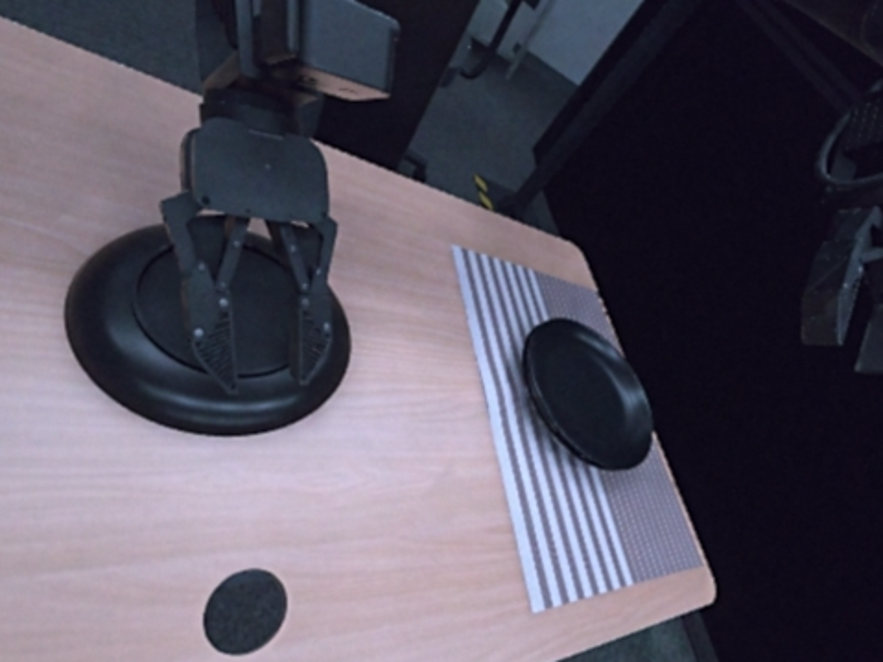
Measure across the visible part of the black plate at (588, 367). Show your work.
True size ≈ 20.8 cm
Edge pixels: (541, 323), (637, 466)
Size in the image = √((637 - 541)² + (466 - 323)²) = 172 px
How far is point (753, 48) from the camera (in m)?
1.158
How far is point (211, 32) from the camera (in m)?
0.254
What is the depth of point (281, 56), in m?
0.152
